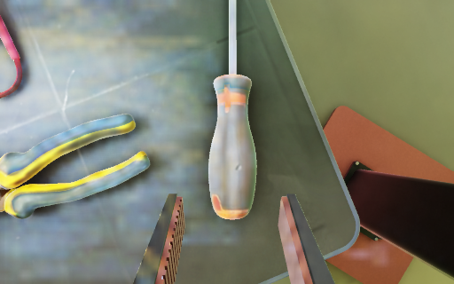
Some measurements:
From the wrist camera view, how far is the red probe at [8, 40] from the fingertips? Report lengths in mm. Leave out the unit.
236

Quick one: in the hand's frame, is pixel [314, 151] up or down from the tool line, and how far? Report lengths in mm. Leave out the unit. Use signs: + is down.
12

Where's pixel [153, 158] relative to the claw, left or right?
left

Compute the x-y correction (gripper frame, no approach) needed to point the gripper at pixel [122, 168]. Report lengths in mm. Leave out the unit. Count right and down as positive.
[-84, 14]

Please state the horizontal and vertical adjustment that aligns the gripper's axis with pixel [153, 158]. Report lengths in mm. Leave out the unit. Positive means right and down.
[-65, 18]

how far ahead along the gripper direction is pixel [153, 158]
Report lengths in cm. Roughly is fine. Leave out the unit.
8

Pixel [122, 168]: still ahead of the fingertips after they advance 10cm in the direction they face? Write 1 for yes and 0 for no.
0

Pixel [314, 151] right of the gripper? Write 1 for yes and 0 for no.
1

